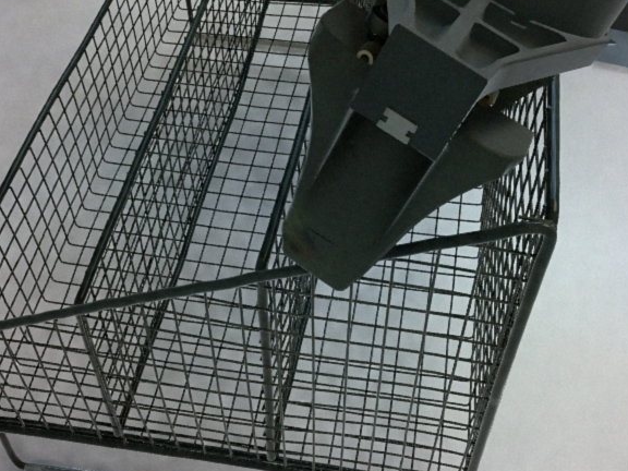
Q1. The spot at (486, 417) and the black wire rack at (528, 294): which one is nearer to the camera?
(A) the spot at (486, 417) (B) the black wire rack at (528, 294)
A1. (B) the black wire rack at (528, 294)

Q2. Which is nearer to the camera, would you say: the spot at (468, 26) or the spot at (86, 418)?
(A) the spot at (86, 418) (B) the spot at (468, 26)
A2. (B) the spot at (468, 26)

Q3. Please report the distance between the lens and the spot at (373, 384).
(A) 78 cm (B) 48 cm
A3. (B) 48 cm

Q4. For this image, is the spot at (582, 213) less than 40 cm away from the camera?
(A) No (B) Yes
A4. (A) No

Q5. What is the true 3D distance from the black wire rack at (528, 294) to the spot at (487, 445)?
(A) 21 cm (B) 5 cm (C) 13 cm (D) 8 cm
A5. (A) 21 cm

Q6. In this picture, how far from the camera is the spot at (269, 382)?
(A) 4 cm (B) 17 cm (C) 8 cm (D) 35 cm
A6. (D) 35 cm

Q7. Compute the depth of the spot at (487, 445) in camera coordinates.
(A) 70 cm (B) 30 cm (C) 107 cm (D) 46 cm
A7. (D) 46 cm

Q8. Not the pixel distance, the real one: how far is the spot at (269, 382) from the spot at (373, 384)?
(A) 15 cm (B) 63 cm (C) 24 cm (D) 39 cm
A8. (A) 15 cm

